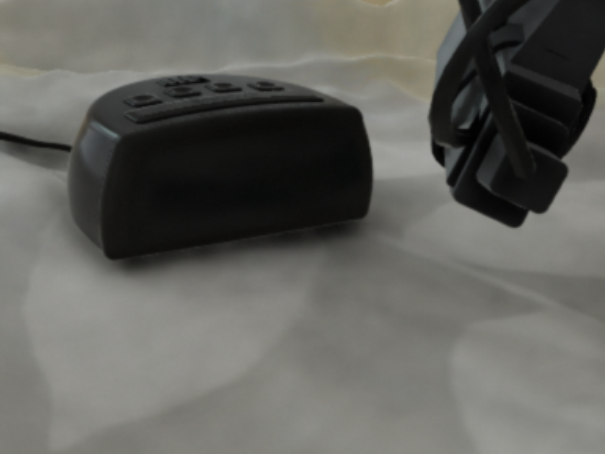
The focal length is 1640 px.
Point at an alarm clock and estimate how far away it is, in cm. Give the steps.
Position in the image: (313, 168)
Endpoints: (66, 180), (367, 132)
Size in pixels = √((367 − 66)² + (180 − 132)²) = 305 px
Actual size ≈ 10.1 cm
Depth = focal length × actual size ÷ size in pixels = 1640 × 10.1 ÷ 305 = 54.3 cm
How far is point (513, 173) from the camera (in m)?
0.377
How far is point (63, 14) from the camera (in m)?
0.759
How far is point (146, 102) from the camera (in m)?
0.529
